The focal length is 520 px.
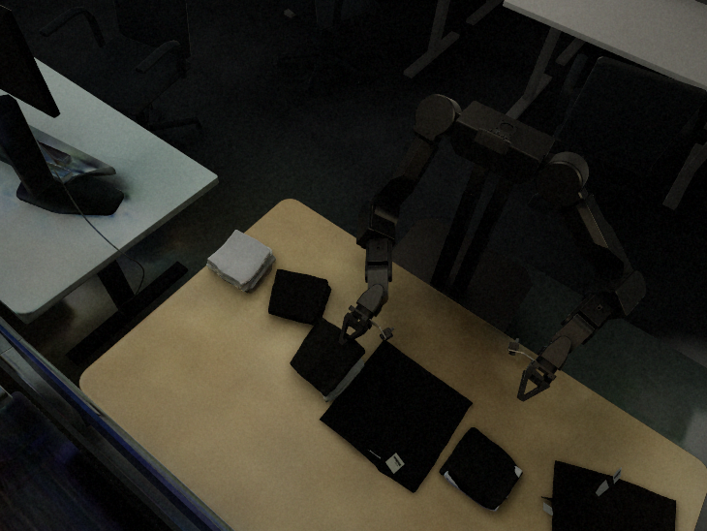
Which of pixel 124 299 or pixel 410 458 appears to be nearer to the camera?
pixel 410 458

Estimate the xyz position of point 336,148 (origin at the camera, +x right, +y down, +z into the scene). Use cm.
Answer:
(-10.1, -69.3, 311.8)

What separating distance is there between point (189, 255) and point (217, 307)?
1085mm

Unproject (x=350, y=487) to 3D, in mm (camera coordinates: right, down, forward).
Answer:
(-9, 571, 1343)

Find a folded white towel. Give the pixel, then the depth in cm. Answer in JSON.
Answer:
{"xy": [250, 254], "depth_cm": 165.4}

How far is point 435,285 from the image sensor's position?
231.0 cm

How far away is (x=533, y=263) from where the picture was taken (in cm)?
273.9

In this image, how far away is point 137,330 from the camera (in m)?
1.548

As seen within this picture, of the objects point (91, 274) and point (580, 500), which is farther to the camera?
point (91, 274)

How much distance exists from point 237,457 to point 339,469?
268 millimetres

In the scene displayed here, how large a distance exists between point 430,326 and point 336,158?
168.5cm

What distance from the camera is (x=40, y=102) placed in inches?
57.03

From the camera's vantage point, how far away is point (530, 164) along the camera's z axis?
4.752ft

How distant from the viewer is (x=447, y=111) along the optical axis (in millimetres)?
1518

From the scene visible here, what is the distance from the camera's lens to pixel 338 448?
1398 millimetres

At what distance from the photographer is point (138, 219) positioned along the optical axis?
1.720 metres

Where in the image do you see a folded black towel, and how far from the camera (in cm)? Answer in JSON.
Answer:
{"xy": [329, 369], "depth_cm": 145.9}

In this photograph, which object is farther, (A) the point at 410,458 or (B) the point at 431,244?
(B) the point at 431,244

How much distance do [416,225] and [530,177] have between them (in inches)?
41.26
